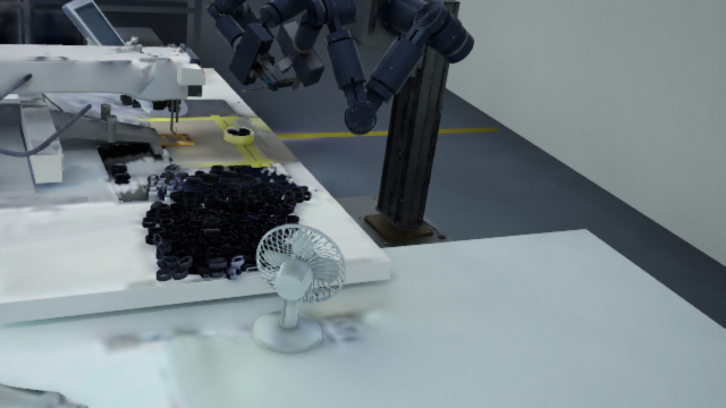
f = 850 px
- 3D dist the white machine @ (146,67) to the small white fan @ (301,338): 0.93 meters
- shallower of the small white fan @ (301,338) and the white machine @ (146,67): the small white fan
- range to the surface at (351,91): 2.08 meters
- closest to lens, the surface at (194,176) or the surface at (220,108): the surface at (194,176)
- distance camera to the surface at (166,132): 2.49 meters
